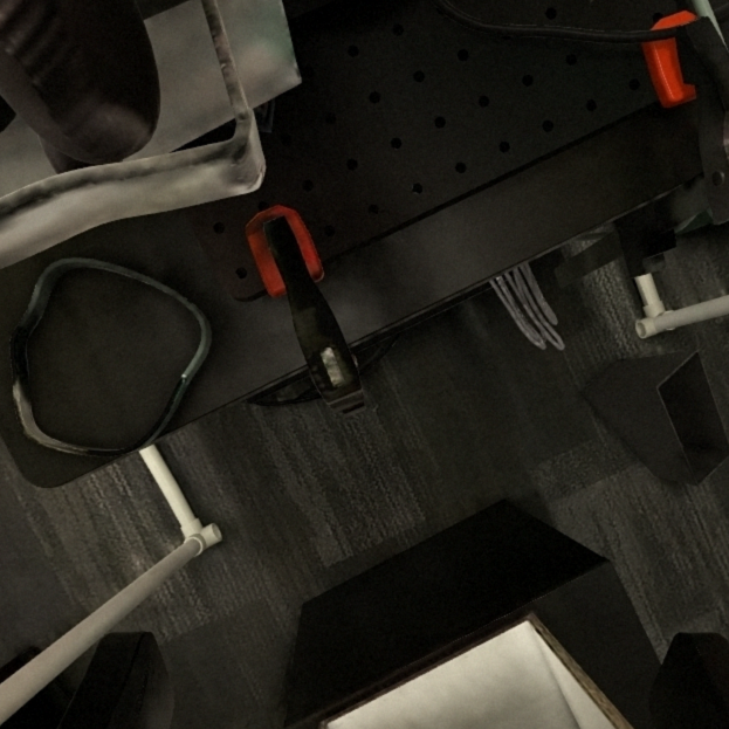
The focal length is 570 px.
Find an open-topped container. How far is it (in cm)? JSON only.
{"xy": [668, 396], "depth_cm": 112.6}
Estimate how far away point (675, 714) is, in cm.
9.2
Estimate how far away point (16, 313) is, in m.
0.304
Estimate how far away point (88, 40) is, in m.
0.124
